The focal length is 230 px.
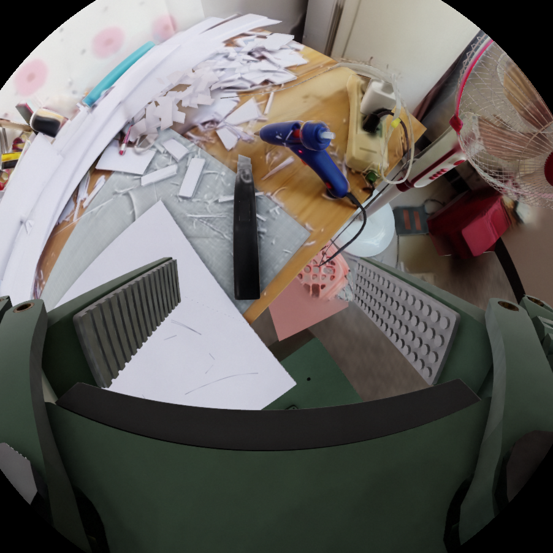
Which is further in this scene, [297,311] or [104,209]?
[297,311]

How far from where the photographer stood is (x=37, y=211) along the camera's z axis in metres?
0.230

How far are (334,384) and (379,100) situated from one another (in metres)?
0.707

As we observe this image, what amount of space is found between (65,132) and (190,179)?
282 millimetres

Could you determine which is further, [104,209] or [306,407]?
[306,407]

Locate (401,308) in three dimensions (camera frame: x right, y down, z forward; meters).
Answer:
(0.041, 0.010, 0.066)

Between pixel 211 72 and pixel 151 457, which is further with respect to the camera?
pixel 211 72

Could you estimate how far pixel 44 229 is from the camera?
0.755 feet

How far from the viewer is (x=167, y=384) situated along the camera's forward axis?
24.7 centimetres

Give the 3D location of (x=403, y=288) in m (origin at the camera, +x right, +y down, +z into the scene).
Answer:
(0.042, 0.004, 0.067)

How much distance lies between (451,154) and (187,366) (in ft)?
2.082

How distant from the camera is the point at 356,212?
3.071 ft

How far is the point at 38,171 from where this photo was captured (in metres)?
0.204

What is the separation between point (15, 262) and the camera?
225 mm

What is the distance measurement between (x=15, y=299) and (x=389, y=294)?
1.847ft

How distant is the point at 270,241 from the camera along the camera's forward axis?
10.51 inches

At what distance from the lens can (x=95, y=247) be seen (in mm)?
255

